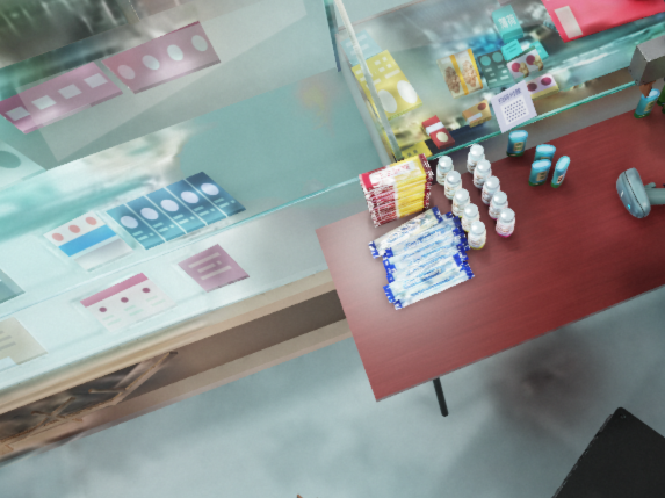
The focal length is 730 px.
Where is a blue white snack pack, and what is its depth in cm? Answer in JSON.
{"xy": [417, 295], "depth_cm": 153.7}
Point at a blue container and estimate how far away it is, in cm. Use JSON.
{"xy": [539, 165], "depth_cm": 155.4}
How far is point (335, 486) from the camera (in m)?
2.109
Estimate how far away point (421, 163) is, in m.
1.537
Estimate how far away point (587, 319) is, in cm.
223.0
